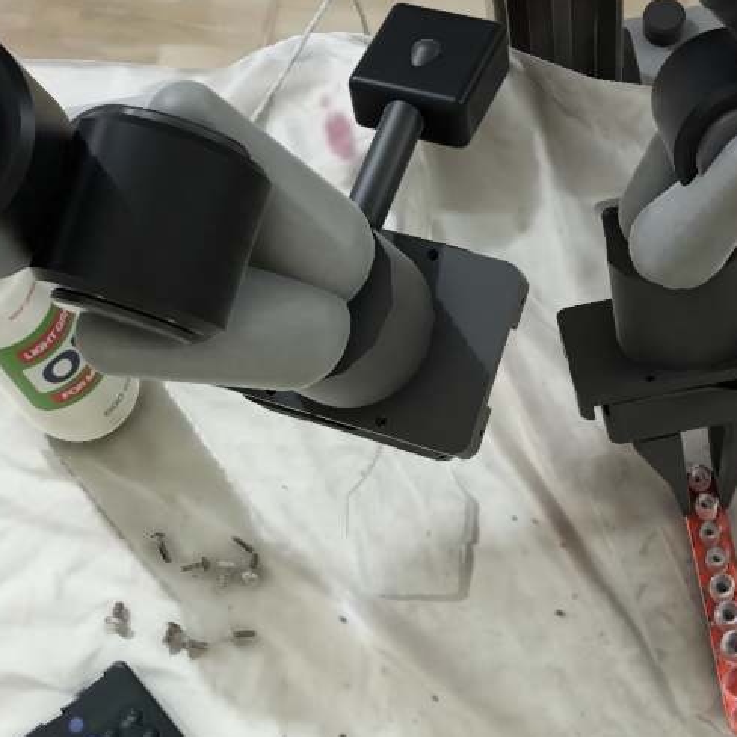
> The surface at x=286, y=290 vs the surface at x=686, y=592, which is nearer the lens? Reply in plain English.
When the surface at x=286, y=290 and the surface at x=686, y=592 are compared by distance to the camera, the closer is the surface at x=286, y=290.
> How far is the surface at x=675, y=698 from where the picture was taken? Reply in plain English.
Seen from the camera, the surface at x=675, y=698 lies at a depth of 31.5 in.
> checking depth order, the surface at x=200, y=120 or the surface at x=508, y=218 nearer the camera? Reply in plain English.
In the comparison between the surface at x=200, y=120 and the surface at x=508, y=218, the closer to the camera is the surface at x=200, y=120.
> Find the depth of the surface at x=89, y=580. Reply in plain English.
Along the camera's viewing axis, the surface at x=89, y=580 is 33.7 in out.
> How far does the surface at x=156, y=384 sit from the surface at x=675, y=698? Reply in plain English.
The surface at x=675, y=698 and the surface at x=156, y=384 are 11.6 in apart.
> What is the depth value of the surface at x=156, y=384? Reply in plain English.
The surface at x=156, y=384 is at a depth of 34.9 in.
